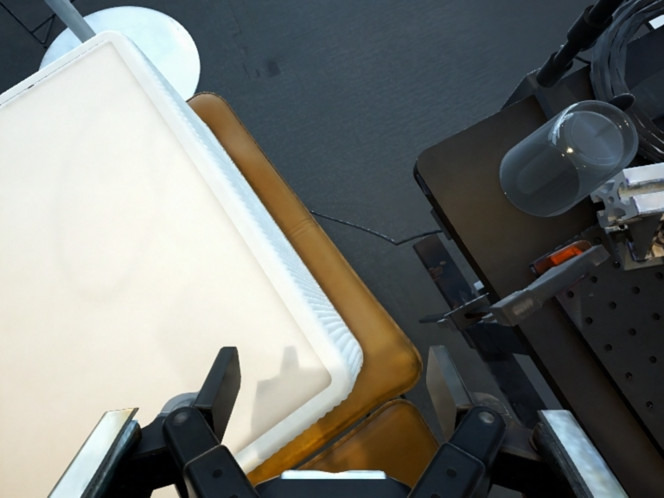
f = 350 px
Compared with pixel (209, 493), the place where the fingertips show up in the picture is higher.
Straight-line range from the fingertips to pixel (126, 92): 26.7 cm.
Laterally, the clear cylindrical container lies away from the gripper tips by 17.0 cm to the right.
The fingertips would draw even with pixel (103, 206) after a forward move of 11.4 cm.
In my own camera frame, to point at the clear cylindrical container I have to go up.
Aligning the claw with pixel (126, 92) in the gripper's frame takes 16.8 cm to the left and 12.4 cm up.
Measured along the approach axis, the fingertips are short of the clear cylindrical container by 12.6 cm.
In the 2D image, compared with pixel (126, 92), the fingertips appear lower.
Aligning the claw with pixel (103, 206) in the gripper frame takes 17.3 cm to the left and 4.2 cm up.
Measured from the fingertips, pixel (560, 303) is 23.4 cm away.
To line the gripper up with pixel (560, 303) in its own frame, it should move 19.5 cm to the right and 4.4 cm down.
